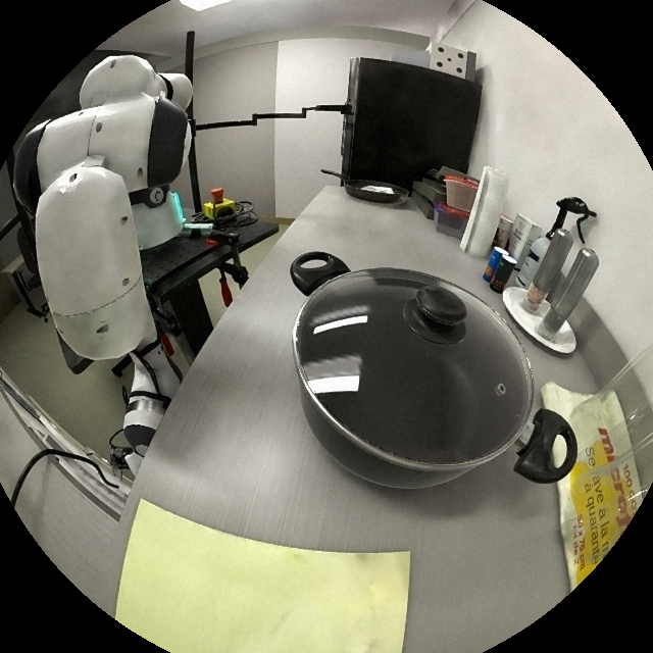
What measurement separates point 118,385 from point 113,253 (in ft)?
5.43

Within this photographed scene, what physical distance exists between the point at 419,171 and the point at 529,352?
3.766 feet

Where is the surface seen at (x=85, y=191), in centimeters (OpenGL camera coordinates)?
(-17.5, 9.8, -9.9)

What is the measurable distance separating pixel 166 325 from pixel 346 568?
463 millimetres

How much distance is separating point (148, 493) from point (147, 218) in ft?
1.65

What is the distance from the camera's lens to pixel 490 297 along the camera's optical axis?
486mm

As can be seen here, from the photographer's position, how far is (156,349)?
12.62 inches

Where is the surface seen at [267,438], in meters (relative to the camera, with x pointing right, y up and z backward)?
(-0.064, -0.121, -0.247)

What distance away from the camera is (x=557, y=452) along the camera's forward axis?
0.686ft

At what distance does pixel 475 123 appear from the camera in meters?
0.82

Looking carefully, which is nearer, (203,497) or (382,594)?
(382,594)

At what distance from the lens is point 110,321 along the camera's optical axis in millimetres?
159

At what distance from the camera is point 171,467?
204mm

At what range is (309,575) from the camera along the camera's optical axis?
0.463ft

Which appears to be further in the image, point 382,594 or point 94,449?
point 94,449

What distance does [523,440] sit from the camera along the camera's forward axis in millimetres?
150

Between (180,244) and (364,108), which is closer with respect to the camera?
(180,244)
